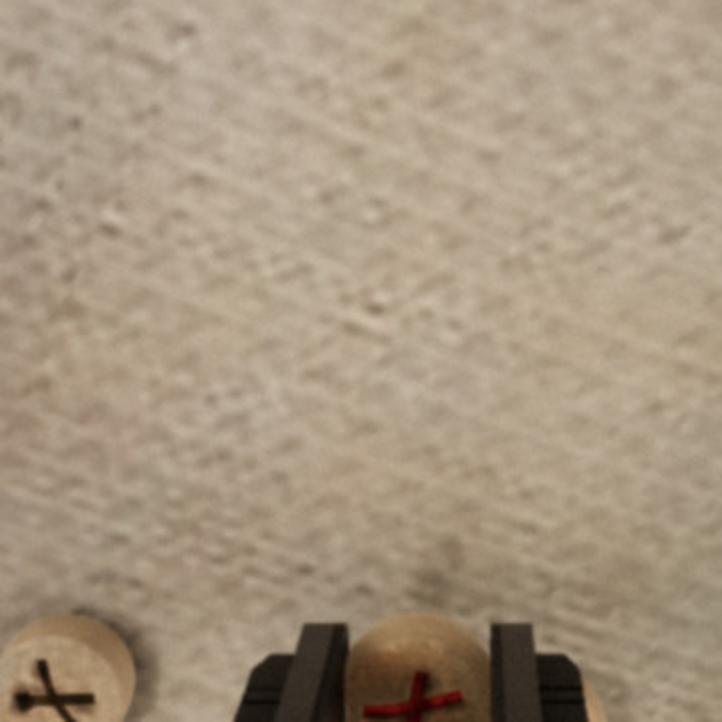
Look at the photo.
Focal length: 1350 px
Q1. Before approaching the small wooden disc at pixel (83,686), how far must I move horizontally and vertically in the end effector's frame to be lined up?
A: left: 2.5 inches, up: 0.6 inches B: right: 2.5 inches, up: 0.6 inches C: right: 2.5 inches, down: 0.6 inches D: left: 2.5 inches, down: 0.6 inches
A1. D

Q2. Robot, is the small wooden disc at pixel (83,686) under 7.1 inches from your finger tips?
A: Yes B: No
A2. A

